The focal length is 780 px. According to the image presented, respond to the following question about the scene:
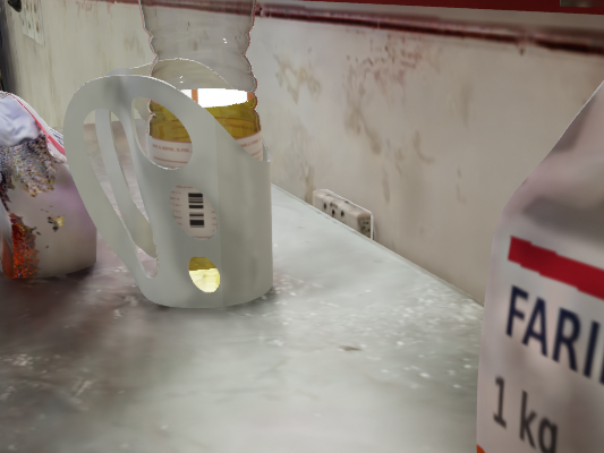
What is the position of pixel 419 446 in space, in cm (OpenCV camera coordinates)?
(5.4, 10.1, 35.8)

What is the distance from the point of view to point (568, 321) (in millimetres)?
253

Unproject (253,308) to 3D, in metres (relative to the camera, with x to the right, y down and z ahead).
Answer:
(-0.031, 0.052, 0.497)

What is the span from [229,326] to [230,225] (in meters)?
0.06

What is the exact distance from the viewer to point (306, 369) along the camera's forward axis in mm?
424

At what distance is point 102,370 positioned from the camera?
1.390ft

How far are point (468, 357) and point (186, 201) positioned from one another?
19.0 cm

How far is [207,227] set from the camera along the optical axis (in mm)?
480

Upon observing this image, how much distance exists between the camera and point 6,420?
1.241ft

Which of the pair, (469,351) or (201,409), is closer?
(201,409)

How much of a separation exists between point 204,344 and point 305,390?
77 millimetres

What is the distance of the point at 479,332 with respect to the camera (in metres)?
0.47

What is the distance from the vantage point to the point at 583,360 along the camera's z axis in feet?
0.82

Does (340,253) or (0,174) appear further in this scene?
(340,253)

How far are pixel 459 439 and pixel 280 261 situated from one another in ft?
0.79

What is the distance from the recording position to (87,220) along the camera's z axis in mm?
546

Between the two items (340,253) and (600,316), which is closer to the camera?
(600,316)
